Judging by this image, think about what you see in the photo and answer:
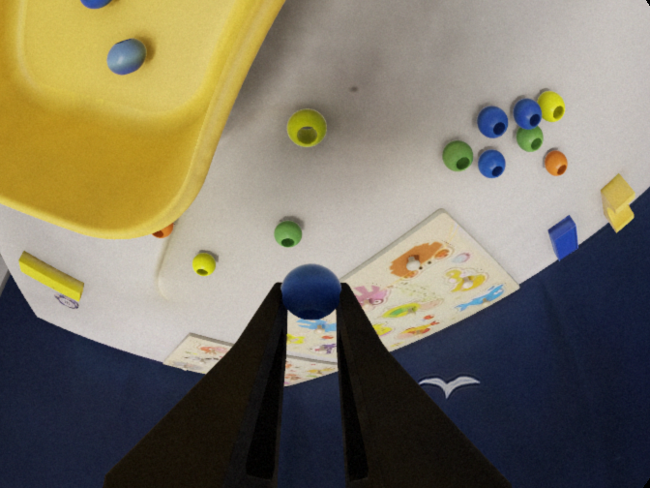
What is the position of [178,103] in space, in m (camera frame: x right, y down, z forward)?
(-0.072, -0.070, 0.114)

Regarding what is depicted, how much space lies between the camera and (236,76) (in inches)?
2.02

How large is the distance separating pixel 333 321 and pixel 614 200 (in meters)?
0.33

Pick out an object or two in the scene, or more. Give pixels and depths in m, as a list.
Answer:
- blue bead (305, 301): 0.078 m
- sea animal puzzle board (430, 287): 0.269 m
- yellow arch block (615, 196): 0.162 m

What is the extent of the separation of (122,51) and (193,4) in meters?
0.04

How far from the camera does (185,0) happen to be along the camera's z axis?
0.08 metres

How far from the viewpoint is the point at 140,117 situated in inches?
4.50

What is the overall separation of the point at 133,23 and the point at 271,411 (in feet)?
0.54

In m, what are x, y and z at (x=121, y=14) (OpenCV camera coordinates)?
(-0.090, -0.103, 0.071)

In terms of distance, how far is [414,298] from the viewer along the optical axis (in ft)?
0.94

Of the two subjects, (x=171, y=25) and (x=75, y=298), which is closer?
(x=171, y=25)

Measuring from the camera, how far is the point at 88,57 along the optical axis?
8.1 cm

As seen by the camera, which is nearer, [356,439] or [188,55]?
[356,439]

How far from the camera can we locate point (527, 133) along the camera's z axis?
127 mm

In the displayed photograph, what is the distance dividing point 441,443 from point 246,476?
0.04 meters

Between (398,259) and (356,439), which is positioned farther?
(398,259)

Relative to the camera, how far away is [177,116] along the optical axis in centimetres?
11.8

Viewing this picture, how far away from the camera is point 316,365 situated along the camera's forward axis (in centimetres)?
46.4
